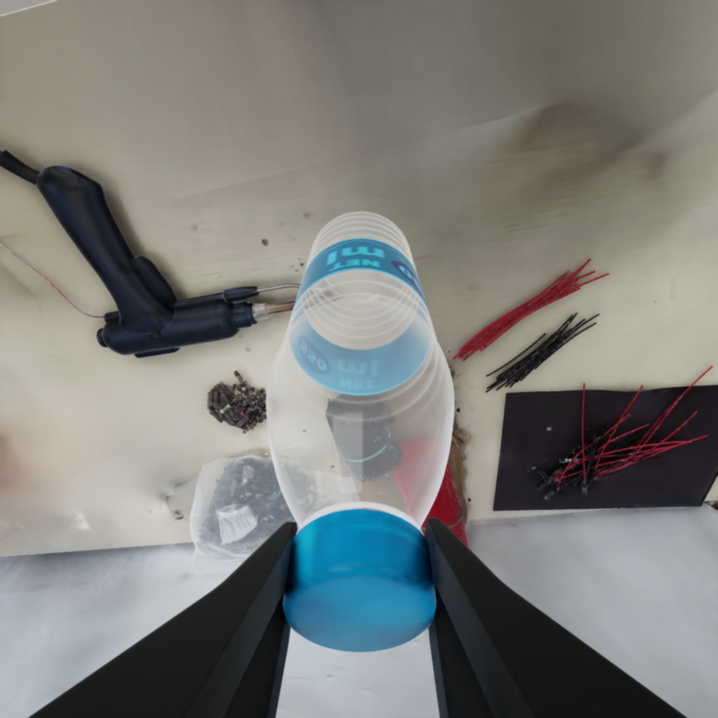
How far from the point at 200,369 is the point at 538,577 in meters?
0.36

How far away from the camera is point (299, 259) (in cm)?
33.0

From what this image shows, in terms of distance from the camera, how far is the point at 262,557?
0.282 ft

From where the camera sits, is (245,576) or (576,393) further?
(576,393)

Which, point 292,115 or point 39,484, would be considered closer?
point 292,115

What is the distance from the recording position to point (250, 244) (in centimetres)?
32.6

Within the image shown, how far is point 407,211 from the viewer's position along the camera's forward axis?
310 mm

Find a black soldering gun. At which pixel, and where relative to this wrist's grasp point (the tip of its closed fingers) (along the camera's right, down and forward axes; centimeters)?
(144, 324), offset (-16.3, -7.1, 22.6)

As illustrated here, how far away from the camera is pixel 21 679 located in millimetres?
421

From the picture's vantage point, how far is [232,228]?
320mm

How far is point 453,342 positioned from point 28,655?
51.7cm

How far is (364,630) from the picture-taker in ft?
0.31

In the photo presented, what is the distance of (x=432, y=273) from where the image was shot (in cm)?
33.2

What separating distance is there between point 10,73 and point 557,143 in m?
0.35

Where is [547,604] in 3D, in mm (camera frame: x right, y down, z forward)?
(168, 218, 393)

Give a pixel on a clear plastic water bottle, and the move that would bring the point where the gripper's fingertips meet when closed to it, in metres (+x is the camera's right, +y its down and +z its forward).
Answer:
[378, 422], offset (0.005, -0.029, 0.002)

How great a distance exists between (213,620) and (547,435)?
39.4 cm

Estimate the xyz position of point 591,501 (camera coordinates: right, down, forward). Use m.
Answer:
(0.235, 0.144, 0.446)

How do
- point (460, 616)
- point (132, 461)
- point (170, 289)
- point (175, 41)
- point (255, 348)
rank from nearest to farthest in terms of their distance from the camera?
point (460, 616) → point (175, 41) → point (170, 289) → point (255, 348) → point (132, 461)
